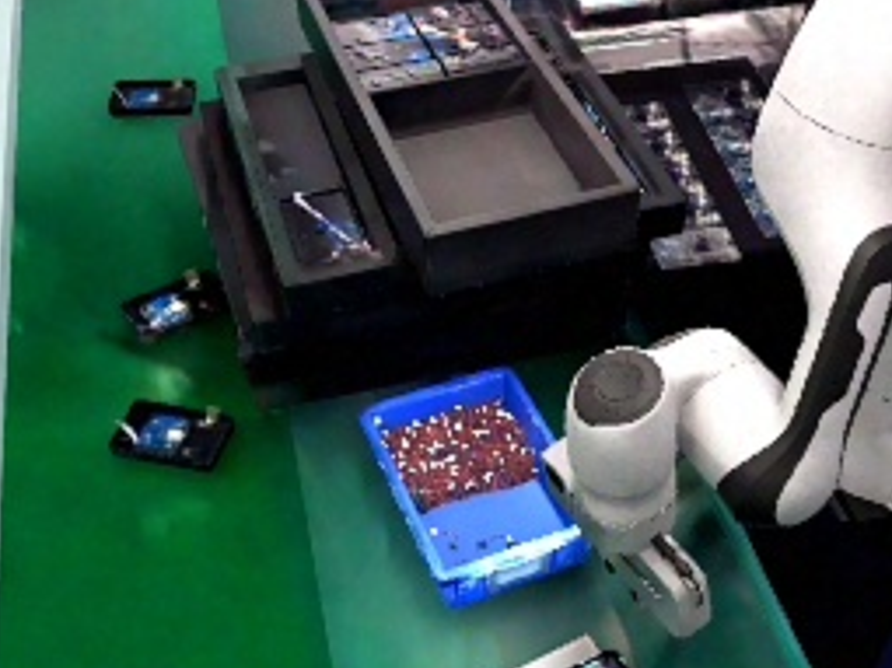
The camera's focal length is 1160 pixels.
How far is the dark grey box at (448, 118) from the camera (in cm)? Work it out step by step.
True size ≈ 23.3 cm
Opposite edges: (363, 159), (553, 70)
Apparent size = √((553 − 363)² + (159 − 70)²) = 210 px
Depth = focal length × true size ÷ apparent size = 1160 × 23.3 ÷ 210 = 128.7 cm
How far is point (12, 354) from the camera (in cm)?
141.3
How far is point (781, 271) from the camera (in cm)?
153.6
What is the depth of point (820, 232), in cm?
78.6
